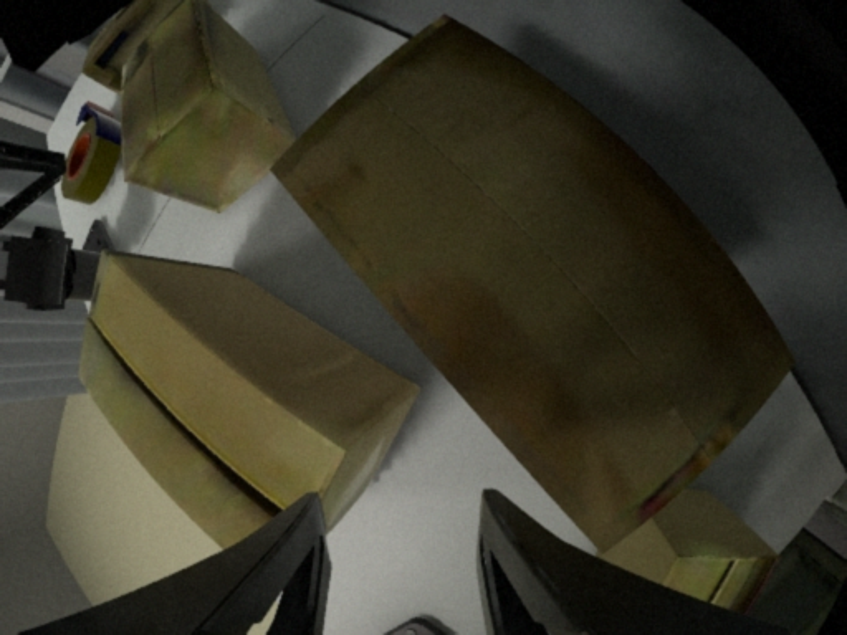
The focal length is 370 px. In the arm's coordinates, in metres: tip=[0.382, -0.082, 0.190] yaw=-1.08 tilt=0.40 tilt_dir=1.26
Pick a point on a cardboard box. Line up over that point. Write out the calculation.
Cardboard box: pixel (240, 387)
Going straight down, the gripper lands at: (471, 397)
Offset right in the picture ≈ -0.087 m
Offset up in the picture ≈ 0.025 m
Picture right, in the arm's axes = (cos(yaw), sin(yaw)) = (cos(-1.08), sin(-1.08)) = (0.471, -0.882)
Picture up, in the arm's axes = (-sin(yaw), cos(yaw)) = (0.882, 0.471)
Move = offset right * picture right + offset up * picture up = -0.087 * (0.471, -0.882) + 0.025 * (0.882, 0.471) = (-0.019, 0.089) m
New position = tip + move = (0.382, -0.082) + (-0.019, 0.089) = (0.363, 0.007) m
Distance to move = sqrt((-0.019)^2 + 0.089^2) = 0.091 m
Lined up before the move (within 0.02 m)? 0.091 >= 0.02, so no
